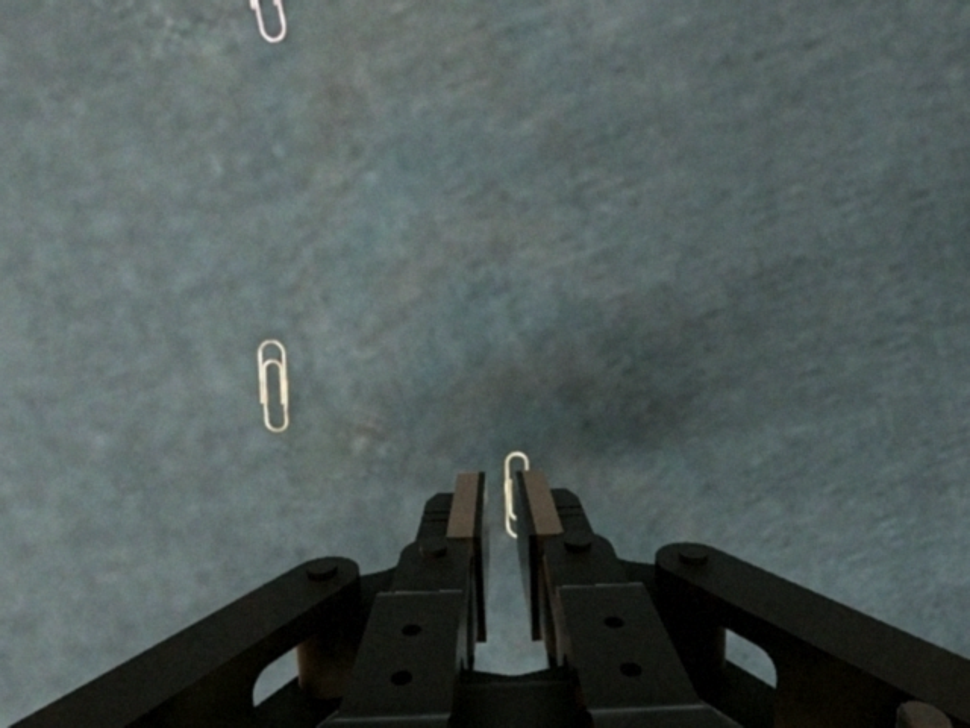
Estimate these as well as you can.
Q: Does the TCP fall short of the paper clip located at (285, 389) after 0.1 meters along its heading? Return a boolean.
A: False
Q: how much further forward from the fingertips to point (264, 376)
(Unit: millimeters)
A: Point (264, 376) is 47 millimeters ahead.
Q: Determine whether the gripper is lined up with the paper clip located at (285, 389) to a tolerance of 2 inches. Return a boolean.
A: False
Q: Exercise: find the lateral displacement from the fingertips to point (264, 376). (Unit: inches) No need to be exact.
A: Roughly 3 inches left.
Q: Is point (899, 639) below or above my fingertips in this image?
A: In the image, point (899, 639) is below the fingertips.
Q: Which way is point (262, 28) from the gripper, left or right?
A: Going by the photo, left.
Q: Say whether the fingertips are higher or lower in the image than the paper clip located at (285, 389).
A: The fingertips are lower in the image.
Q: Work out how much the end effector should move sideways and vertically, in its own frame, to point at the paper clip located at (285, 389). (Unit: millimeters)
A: Move 64 millimeters left and 21 millimeters up.
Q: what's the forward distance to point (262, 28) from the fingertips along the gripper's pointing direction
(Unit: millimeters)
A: Approx. 48 millimeters.
